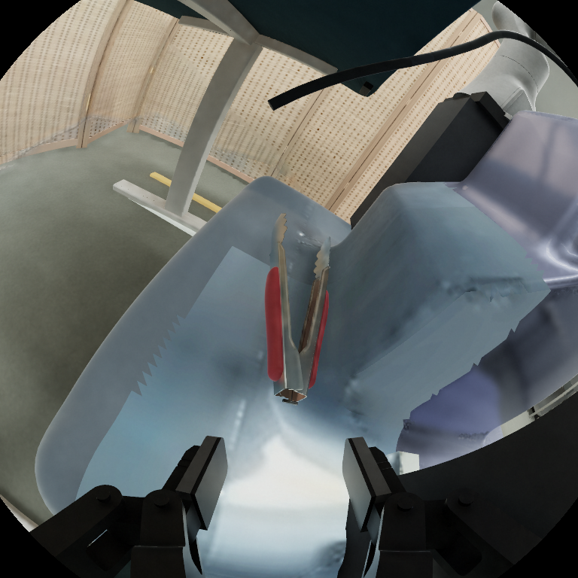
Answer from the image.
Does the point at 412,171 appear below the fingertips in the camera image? no
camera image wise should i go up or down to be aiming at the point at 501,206 up
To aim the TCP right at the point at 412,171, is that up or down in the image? up
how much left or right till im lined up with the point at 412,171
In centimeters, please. right by 19.3
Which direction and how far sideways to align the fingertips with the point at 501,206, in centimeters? right by 21.3
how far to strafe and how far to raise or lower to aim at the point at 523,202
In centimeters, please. right by 22.0; up by 15.2
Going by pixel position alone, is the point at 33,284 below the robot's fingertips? no
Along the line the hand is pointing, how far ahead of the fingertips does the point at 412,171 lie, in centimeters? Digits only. 23.5
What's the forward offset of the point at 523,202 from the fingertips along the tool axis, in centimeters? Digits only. 6.1
